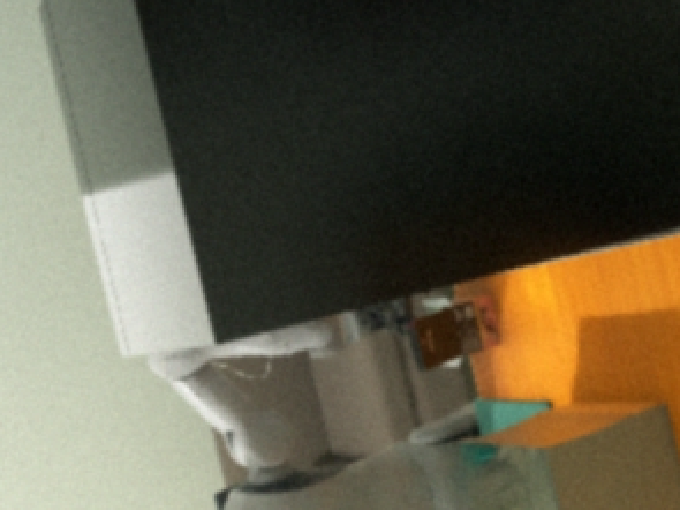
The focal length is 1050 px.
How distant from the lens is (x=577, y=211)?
1.616 m

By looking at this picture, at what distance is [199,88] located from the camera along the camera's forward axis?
142.3 cm

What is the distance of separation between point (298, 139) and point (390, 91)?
0.162 meters

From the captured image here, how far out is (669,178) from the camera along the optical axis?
1.687 meters

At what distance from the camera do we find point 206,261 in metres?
1.402

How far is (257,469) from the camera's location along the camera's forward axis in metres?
2.354

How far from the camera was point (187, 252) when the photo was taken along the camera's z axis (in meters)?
1.423

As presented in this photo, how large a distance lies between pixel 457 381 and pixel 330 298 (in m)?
2.601

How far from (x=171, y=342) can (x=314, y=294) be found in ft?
0.901

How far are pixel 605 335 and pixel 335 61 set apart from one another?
0.818m

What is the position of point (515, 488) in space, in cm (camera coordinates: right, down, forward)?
(34.6, 46.1, 207.0)

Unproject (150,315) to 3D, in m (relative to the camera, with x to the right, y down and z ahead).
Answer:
(-0.290, 0.093, 1.690)

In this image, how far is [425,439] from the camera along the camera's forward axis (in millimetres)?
2588

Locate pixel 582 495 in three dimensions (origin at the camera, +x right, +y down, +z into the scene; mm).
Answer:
(408, 406, 1754)

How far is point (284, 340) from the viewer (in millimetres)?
2249

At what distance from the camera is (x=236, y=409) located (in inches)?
91.39
